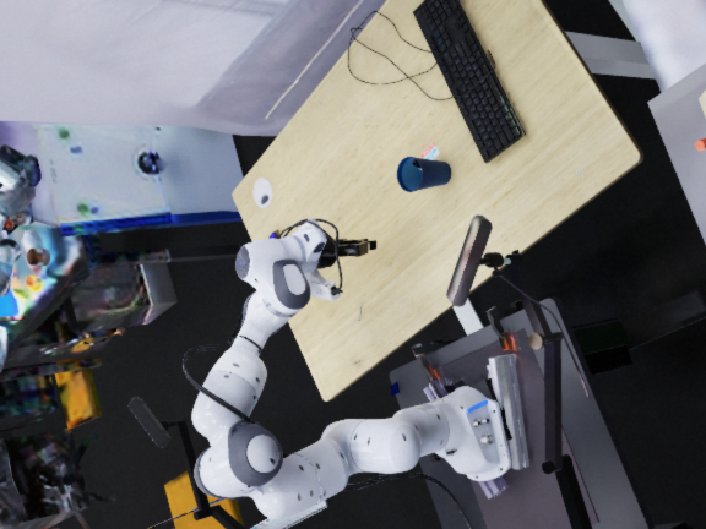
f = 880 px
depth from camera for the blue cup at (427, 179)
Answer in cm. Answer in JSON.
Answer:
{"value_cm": 211}
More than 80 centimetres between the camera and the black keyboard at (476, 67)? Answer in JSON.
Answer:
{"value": true}
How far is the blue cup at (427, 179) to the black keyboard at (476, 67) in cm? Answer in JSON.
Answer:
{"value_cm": 28}
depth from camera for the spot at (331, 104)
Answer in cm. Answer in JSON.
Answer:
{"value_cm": 248}
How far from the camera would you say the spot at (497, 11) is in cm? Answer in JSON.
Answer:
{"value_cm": 204}
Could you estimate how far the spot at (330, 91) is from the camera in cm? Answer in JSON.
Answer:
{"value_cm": 247}
